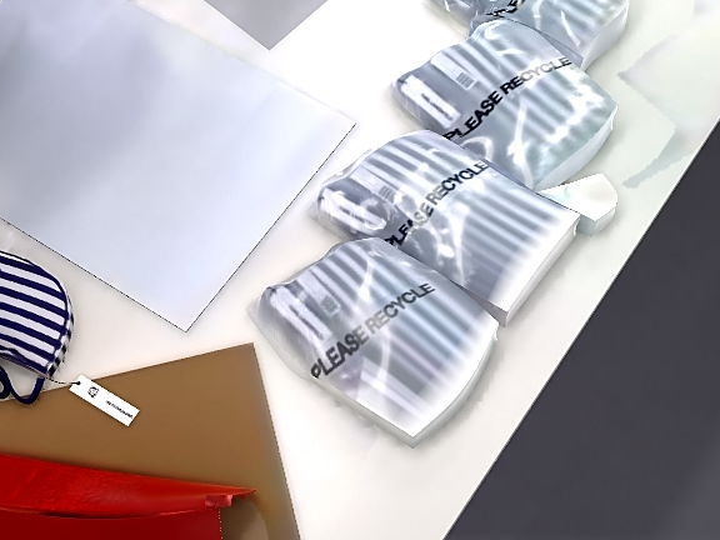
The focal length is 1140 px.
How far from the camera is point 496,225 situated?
5.819ft

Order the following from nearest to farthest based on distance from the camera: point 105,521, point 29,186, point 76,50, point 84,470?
point 105,521 → point 84,470 → point 29,186 → point 76,50

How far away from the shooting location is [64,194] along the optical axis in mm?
1885

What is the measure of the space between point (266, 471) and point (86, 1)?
0.95 m

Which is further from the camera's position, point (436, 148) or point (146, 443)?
point (436, 148)

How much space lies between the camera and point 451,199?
179.1 cm

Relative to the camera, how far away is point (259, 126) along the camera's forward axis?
1.95 metres

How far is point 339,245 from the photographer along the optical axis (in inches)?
71.41

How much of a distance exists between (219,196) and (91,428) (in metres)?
0.44

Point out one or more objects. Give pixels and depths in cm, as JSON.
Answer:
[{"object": "bagged striped pouch", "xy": [454, 189], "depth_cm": 179.9}, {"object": "brown cardboard sheet", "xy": [224, 410], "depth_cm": 171.8}]

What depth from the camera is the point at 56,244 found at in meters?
1.84

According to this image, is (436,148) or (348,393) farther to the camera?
(436,148)

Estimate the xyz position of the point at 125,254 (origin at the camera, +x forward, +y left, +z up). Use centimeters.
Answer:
(183.5, 37.9, 2.5)

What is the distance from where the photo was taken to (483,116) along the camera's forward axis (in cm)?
188.9

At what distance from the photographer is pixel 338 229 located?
6.024 ft

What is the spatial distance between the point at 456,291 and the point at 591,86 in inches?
17.64

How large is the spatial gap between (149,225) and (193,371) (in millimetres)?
271

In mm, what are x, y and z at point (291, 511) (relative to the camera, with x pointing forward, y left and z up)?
(1648, 99, -351)
